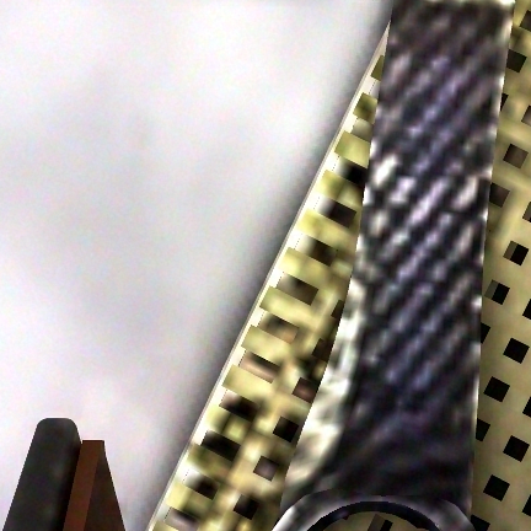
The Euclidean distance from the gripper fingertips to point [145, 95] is 3.9 inches.
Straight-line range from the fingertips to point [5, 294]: 3.9 inches.
